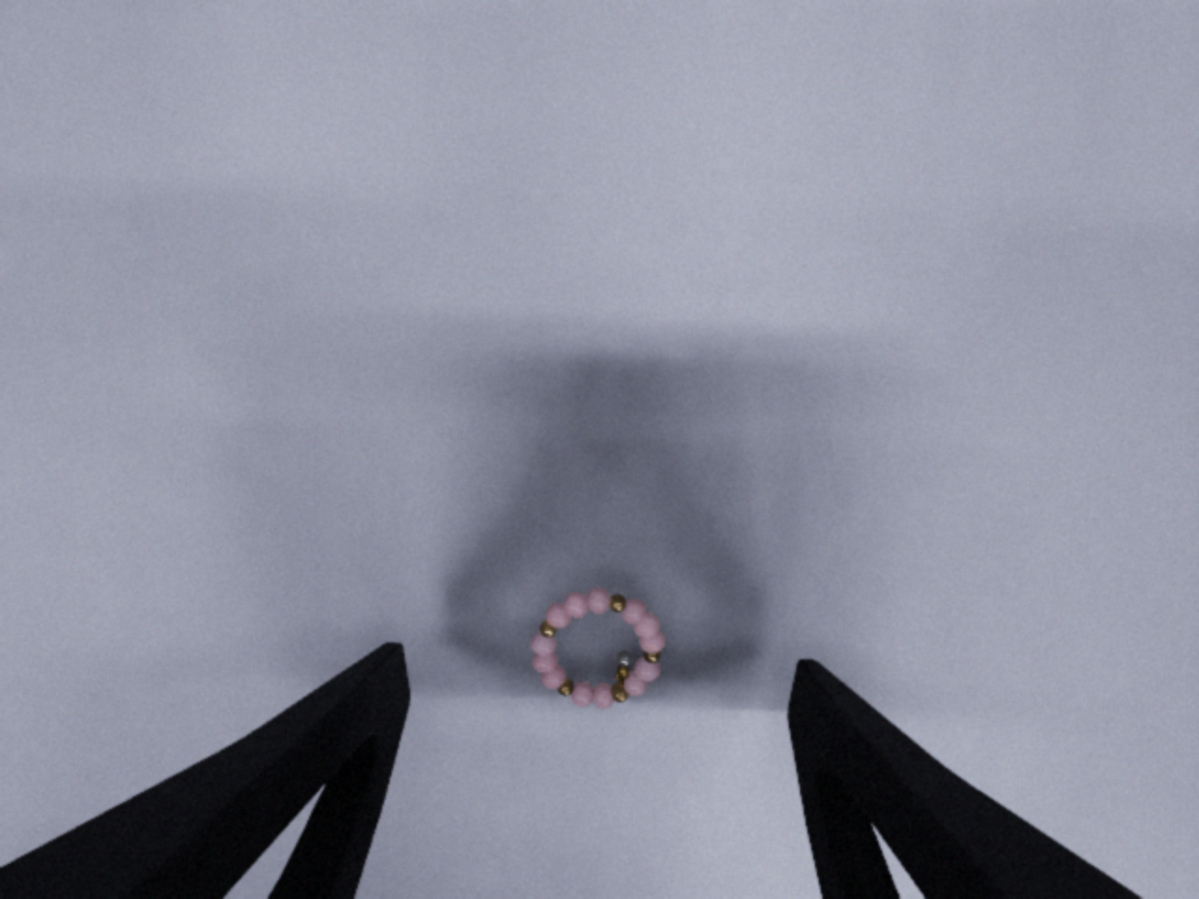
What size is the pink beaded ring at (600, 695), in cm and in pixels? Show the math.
True span ≈ 2.4 cm
Opposite edges: (539, 630), (659, 668)
Span in the image = √((659 - 539)² + (668 - 630)²) = 126 px
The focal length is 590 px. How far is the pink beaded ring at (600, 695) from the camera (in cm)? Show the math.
Distance from the camera = focal length × true span / span in the image = 590 × 2.4 / 126 = 11.2 cm
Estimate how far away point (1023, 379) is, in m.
0.099
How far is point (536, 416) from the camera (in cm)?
10.4
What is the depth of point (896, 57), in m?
0.084
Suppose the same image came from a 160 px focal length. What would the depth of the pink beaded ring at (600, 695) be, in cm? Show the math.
Distance from the camera = focal length × true span / span in the image = 160 × 2.4 / 126 = 3.0 cm
